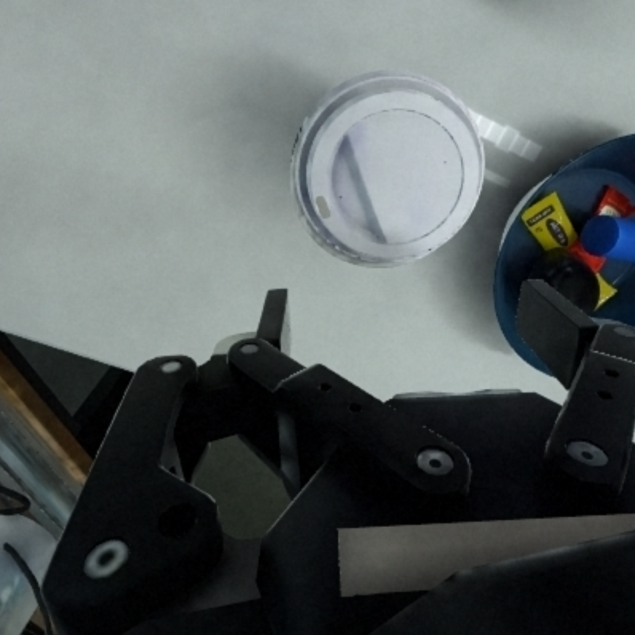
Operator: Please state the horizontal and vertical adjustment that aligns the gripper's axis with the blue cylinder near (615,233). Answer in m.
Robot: right 0.170 meters / down 0.014 meters
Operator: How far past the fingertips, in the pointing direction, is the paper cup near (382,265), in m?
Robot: 0.052 meters
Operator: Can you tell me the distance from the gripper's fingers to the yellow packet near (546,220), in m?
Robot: 0.208 meters
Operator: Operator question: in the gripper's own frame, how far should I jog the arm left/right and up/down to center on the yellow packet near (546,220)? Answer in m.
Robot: right 0.140 meters / down 0.015 meters
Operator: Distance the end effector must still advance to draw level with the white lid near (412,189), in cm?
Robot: 4.1 centimeters
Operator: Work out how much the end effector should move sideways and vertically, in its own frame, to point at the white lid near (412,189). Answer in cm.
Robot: right 1.2 centimeters / up 3.3 centimeters
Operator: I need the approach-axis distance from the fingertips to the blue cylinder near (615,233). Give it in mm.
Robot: 118 millimeters
